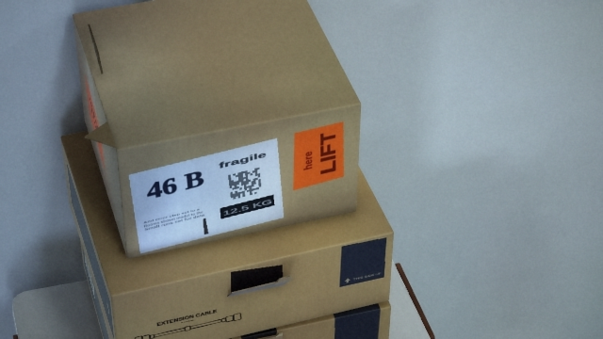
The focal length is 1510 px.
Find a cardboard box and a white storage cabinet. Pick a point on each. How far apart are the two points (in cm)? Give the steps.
Cardboard box: pixel (260, 141), depth ≈ 154.2 cm
White storage cabinet: pixel (415, 304), depth ≈ 184.5 cm
Gap across the image ≈ 26.6 cm
Depth gap = 184.5 − 154.2 = 30.3 cm
Distance = √(gap across the image² + depth gap²) = √(26.6² + 30.3²) = 40.3 cm
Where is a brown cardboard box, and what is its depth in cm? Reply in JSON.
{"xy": [136, 292], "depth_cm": 156.5}
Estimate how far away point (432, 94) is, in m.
1.903
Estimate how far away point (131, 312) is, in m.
1.582
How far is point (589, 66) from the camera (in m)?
1.951
